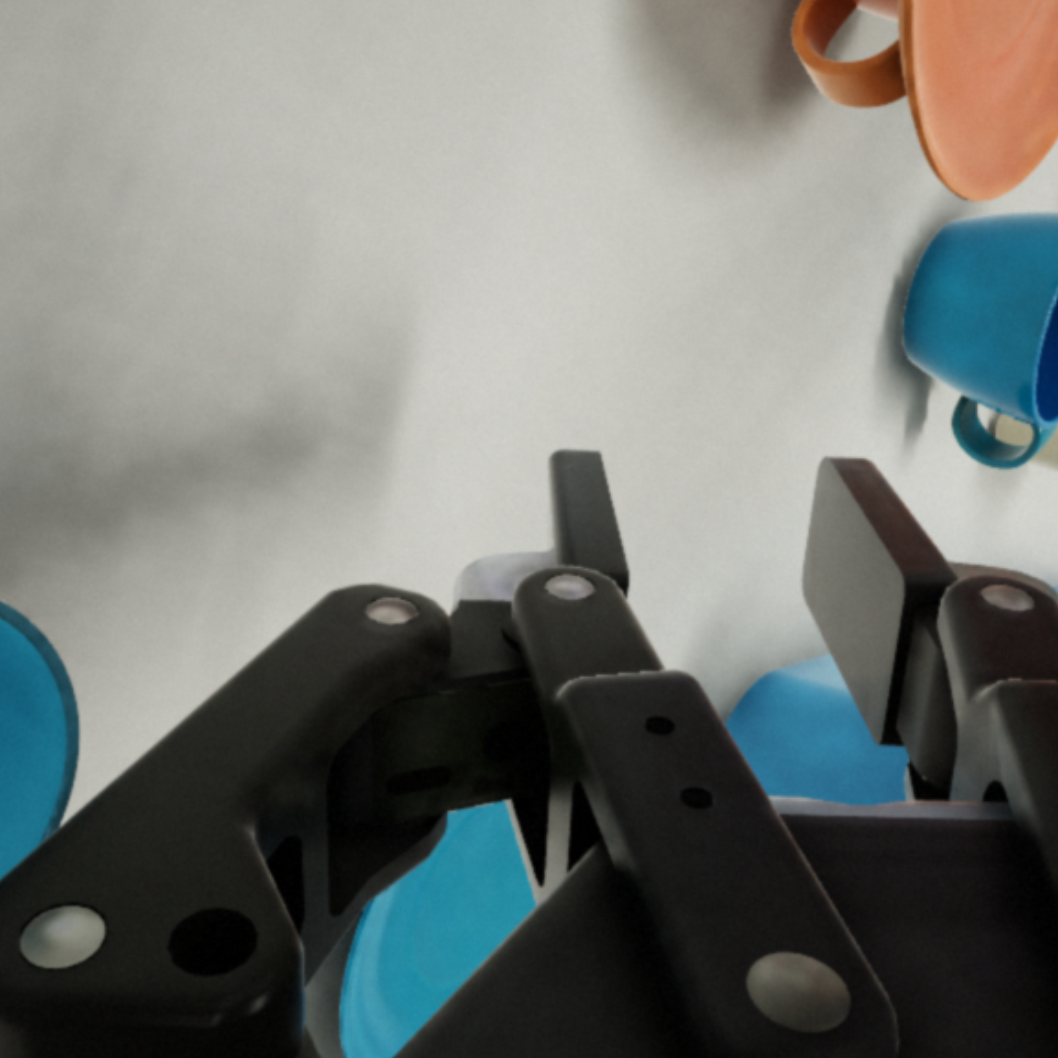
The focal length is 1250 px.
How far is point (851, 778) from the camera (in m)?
0.32
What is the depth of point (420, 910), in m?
0.26
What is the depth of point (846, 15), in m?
0.24
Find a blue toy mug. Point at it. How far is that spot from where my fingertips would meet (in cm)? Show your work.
Where the fingertips would meet: pixel (700, 512), depth ≈ 17.3 cm
Blue toy mug: pixel (1014, 338), depth ≈ 32.1 cm
Forward = object depth − fingertip depth = 32.1 − 17.3 = 14.8 cm
Right of the fingertips ≈ 11.1 cm
Down from the fingertips ≈ -4.0 cm
Distance = √(forward² + right² + down²) = √(14.8² + 11.1² + (-4.0)²) = 18.9 cm
